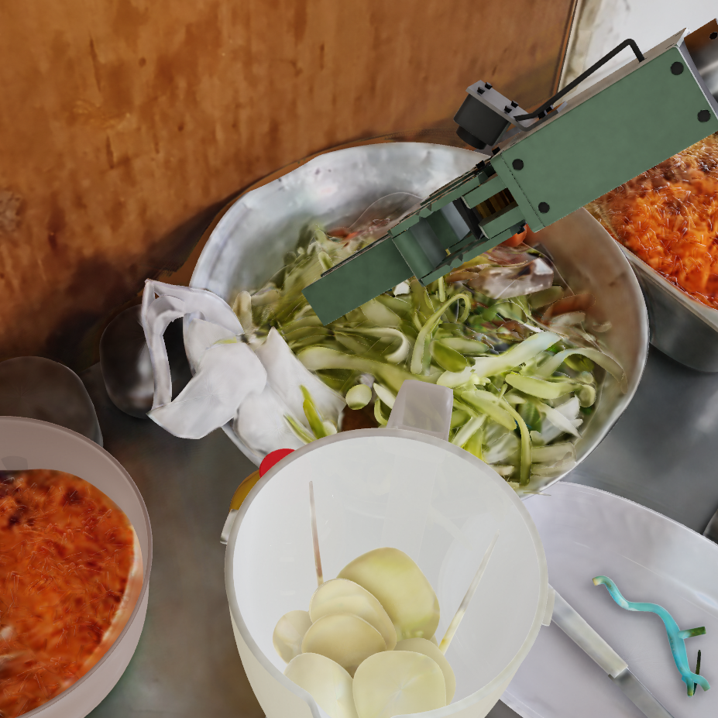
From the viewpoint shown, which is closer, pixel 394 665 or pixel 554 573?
pixel 394 665

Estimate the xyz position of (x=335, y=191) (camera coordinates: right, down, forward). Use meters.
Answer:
(-0.024, -0.173, 1.060)

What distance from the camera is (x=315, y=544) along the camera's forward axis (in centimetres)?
55.7

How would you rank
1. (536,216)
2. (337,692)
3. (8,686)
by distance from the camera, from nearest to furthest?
1. (536,216)
2. (337,692)
3. (8,686)

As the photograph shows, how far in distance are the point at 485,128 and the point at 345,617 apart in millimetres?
261

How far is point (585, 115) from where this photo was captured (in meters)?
0.451

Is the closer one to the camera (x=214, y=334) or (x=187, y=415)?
(x=187, y=415)

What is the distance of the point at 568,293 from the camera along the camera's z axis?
40.15 inches

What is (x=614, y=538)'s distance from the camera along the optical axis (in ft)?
2.960

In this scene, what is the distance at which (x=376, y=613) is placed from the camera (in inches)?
21.73

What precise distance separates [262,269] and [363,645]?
55.1 cm

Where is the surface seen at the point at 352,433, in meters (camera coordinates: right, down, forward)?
(-0.003, 0.036, 0.500)

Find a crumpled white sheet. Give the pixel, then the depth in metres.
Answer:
(215, 351), 0.862 metres

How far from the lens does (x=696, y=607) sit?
0.880 meters

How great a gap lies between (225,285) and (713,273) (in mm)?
474

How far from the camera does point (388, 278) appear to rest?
1.770 ft

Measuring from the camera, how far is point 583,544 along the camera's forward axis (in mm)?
911

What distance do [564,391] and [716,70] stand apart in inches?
18.28
